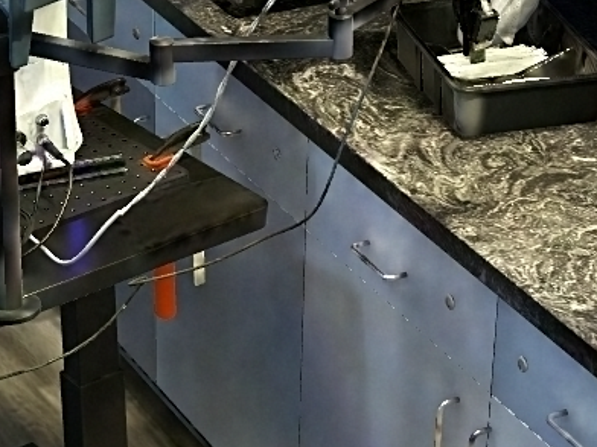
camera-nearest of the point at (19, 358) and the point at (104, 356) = The point at (104, 356)
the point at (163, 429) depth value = 4.13 metres
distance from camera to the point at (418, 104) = 3.38 metres
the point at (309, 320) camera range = 3.51 metres
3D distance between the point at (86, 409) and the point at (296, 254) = 0.39 metres
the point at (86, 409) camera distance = 3.52 metres
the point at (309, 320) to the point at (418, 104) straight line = 0.37 metres
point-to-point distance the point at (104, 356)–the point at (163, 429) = 0.64 metres
